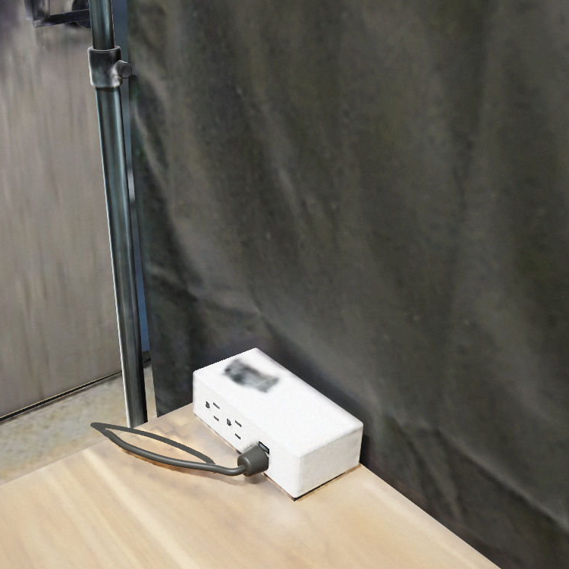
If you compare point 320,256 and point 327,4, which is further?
point 320,256

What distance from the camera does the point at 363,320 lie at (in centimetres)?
64.3

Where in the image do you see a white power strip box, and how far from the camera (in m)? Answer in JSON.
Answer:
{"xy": [229, 397], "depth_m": 0.706}

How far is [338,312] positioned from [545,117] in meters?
0.250

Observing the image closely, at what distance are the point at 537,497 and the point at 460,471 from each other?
6.6 cm

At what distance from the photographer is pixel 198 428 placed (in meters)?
0.746

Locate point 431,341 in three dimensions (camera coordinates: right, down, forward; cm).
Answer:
(10.0, 3.9, 59.0)

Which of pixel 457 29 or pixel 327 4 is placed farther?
pixel 327 4

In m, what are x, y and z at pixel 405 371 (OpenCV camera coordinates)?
(0.087, 0.063, 0.625)

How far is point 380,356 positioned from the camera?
2.107ft

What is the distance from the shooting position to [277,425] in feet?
2.221

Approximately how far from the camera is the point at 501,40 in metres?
0.467

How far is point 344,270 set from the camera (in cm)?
63.9

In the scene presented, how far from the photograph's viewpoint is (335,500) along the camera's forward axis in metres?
0.673

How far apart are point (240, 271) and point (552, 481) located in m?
0.328

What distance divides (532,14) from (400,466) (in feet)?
1.196

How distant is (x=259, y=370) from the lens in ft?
2.441

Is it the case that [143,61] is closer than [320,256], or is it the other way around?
[320,256]
